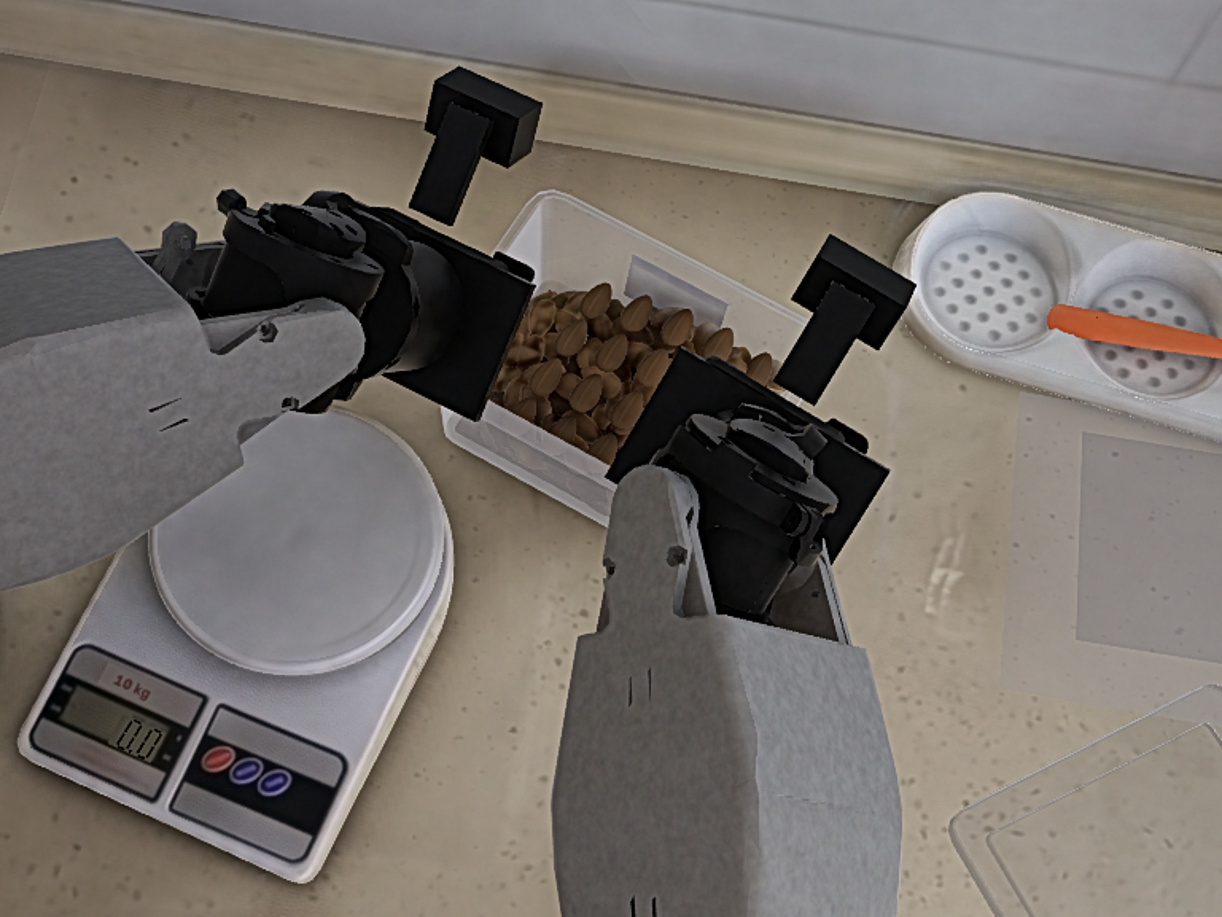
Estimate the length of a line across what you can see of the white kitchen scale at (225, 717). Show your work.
Real size: about 21.8 cm
Opposite edges: (159, 821), (365, 415)
Apparent size = sqrt((365 - 159)^2 + (821 - 415)^2) = 455 px
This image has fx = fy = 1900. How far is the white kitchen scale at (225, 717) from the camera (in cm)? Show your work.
Depth = focal length * real size / apparent size = 1900 * 21.8 / 455 = 91.0 cm
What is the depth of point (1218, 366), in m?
1.035
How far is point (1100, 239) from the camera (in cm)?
104.0
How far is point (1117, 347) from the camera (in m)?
1.039
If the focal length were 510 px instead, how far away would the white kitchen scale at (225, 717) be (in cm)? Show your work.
Depth = focal length * real size / apparent size = 510 * 21.8 / 455 = 24.4 cm
